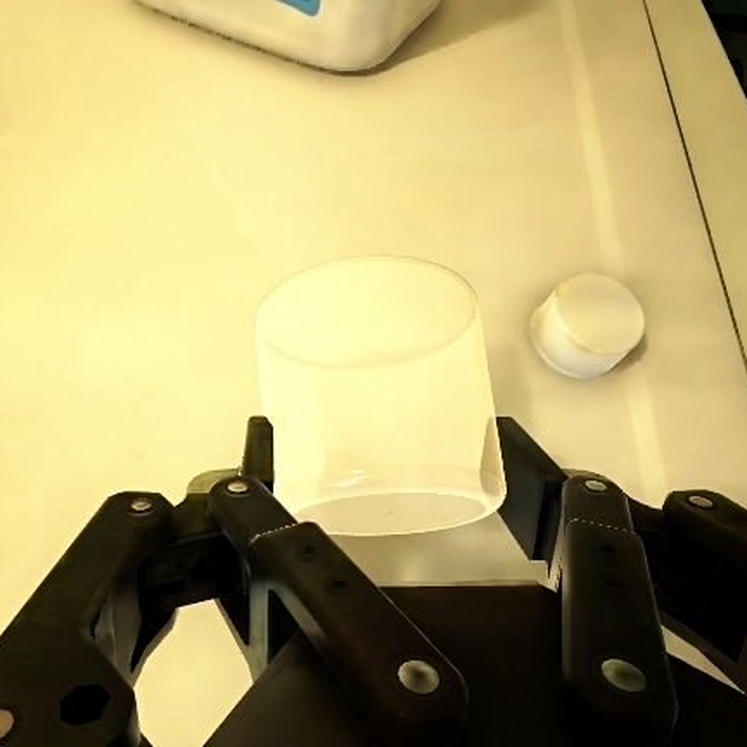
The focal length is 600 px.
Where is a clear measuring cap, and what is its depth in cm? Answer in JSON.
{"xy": [408, 357], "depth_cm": 14.2}
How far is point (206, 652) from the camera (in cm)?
18.0
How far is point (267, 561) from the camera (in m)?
0.094
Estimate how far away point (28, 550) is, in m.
0.191
